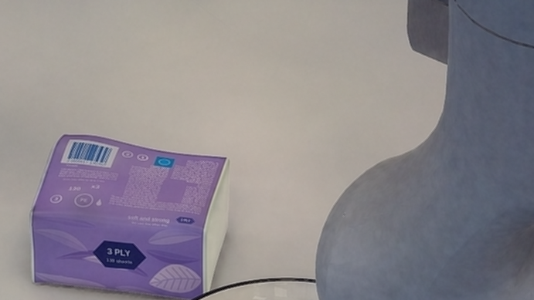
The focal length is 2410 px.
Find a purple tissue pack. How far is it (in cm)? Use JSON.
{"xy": [80, 240], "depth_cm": 166.2}
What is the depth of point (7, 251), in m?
1.727
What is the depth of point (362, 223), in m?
1.129
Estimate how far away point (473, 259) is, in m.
1.072
